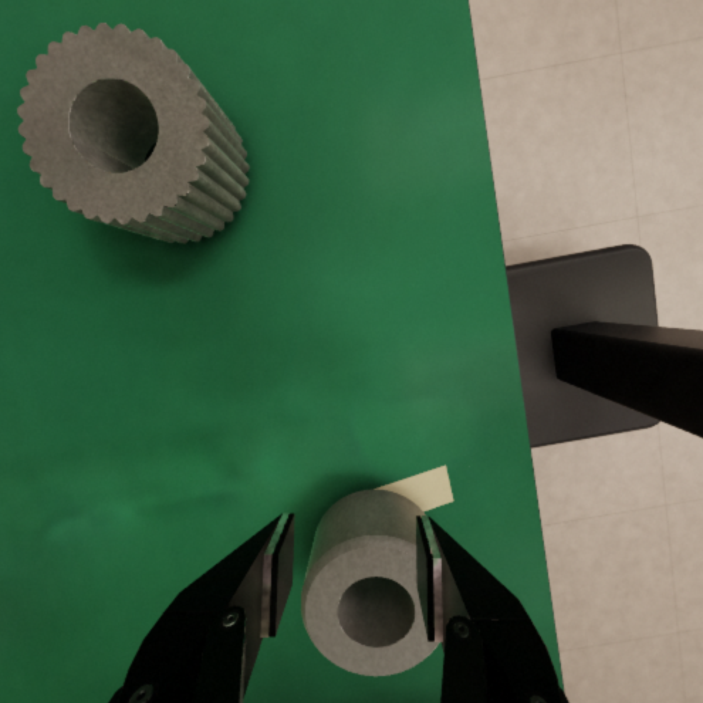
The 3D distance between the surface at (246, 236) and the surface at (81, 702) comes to 433 millimeters.
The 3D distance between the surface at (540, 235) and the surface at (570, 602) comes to 1577 millimeters.
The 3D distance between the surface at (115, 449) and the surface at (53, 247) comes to 166 millimeters.
